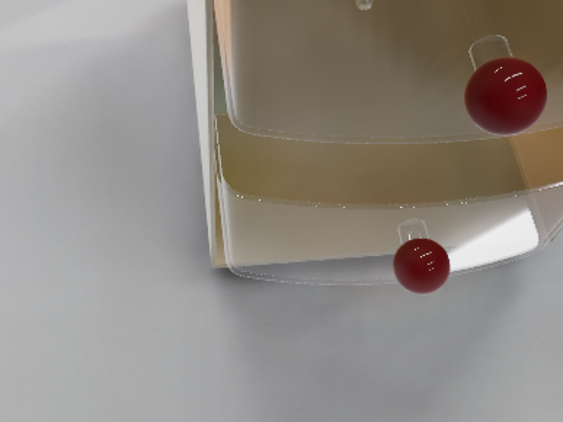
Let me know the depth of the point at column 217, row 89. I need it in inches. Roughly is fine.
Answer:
9
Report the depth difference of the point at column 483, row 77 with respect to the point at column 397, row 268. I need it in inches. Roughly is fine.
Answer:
-3
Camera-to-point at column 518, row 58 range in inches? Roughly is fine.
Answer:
7
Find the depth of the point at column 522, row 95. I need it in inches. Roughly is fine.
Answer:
7
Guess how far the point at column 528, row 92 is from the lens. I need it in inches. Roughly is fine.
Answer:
7
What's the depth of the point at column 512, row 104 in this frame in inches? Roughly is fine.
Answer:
7
